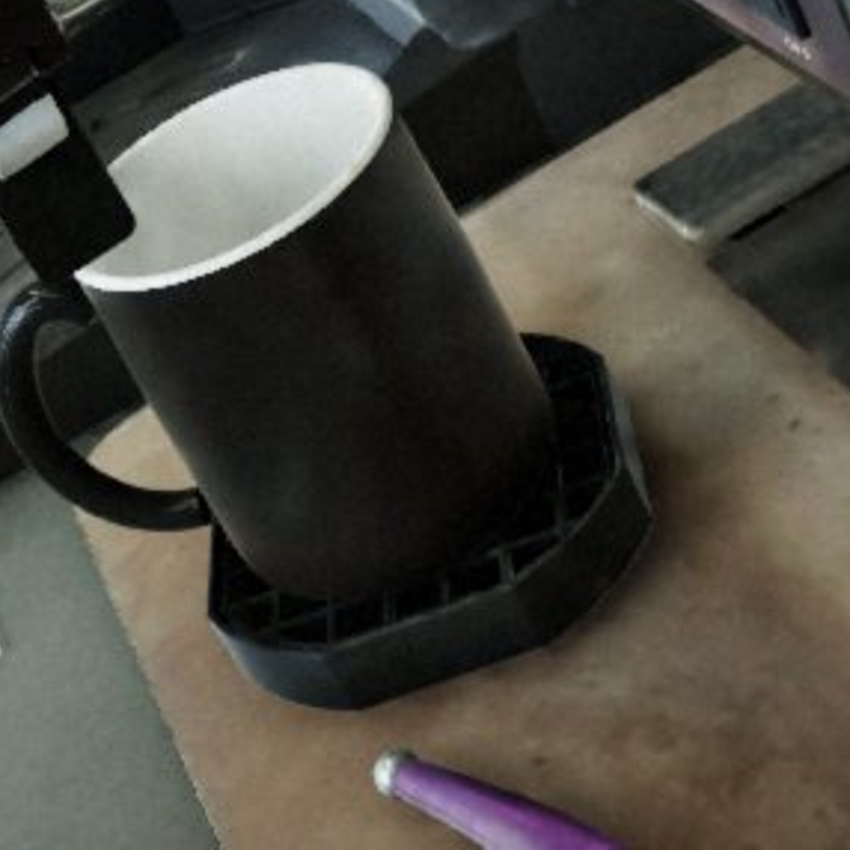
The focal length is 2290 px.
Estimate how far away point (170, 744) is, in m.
0.561
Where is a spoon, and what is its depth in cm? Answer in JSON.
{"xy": [500, 821], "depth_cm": 46.2}
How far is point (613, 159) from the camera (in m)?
0.674
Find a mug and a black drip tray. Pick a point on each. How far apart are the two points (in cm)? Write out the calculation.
Mug: at (378, 414), depth: about 49.9 cm
Black drip tray: at (387, 661), depth: about 51.6 cm
Gap in the image plane: about 5.6 cm
Depth gap = 51.6 - 49.9 = 1.7 cm
Total distance = sqrt(gap in the image plane^2 + depth gap^2) = sqrt(5.6^2 + 1.7^2) = 5.9 cm
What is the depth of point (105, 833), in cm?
54.5
